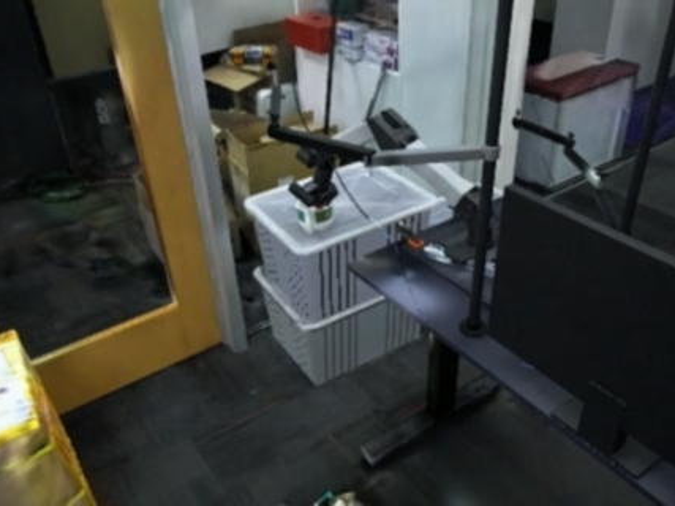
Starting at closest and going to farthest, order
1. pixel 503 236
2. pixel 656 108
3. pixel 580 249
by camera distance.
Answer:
pixel 580 249
pixel 503 236
pixel 656 108

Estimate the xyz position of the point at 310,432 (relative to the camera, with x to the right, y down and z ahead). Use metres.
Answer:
(-0.093, 0.616, 2.170)

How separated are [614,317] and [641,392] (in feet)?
0.43

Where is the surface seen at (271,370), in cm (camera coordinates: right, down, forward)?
(-25.6, 45.4, 243.1)

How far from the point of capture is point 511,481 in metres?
1.98

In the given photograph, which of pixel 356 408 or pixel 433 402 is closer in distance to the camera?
pixel 433 402

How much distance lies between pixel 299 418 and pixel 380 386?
1.063 ft

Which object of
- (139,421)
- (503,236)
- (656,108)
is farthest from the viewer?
(139,421)

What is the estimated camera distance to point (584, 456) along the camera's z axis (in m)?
2.04

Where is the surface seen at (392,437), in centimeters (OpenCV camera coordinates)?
(17.8, 59.3, 204.3)

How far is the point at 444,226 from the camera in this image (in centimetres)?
182.7

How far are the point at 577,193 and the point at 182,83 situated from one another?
2365 mm

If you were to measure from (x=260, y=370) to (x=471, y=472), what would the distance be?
2.858ft

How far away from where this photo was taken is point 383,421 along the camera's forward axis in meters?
2.20

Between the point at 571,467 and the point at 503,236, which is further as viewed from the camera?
the point at 571,467

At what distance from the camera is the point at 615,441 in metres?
1.12

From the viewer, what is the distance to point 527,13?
8.590 feet

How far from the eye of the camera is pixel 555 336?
114.7cm

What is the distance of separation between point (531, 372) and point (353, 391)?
3.558 ft

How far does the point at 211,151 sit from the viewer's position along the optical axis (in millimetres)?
2063

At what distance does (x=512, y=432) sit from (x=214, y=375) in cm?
110.8

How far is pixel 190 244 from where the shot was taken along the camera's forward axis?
89.71 inches

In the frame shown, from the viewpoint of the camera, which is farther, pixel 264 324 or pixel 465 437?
pixel 264 324
